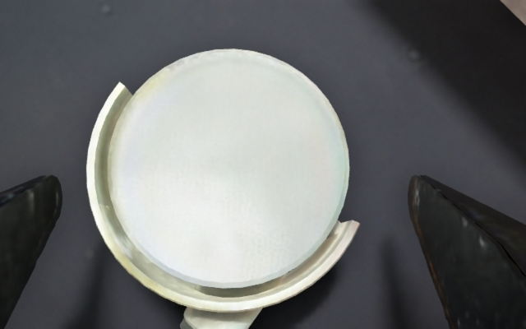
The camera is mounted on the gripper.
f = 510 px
The in-plane displacement between the gripper axis and the surface at (325, 71) amounts to 2.1 centimetres to the right and 1.1 centimetres up.
Depth-wise, along the approach, the surface at (63, 317) lies in front of the fingers by 0.8 centimetres.
Lining the jaws up with the surface at (478, 54) requires a translation of 6.0 centimetres to the right and 1.5 centimetres up.
To reach the surface at (63, 317), the hand has to go left.
Along the tool axis, the surface at (478, 54) sits beyond the tool tip by 4.4 centimetres.
Projected onto the approach axis, the distance from the fingertips to the surface at (325, 71) comes to 4.2 centimetres.
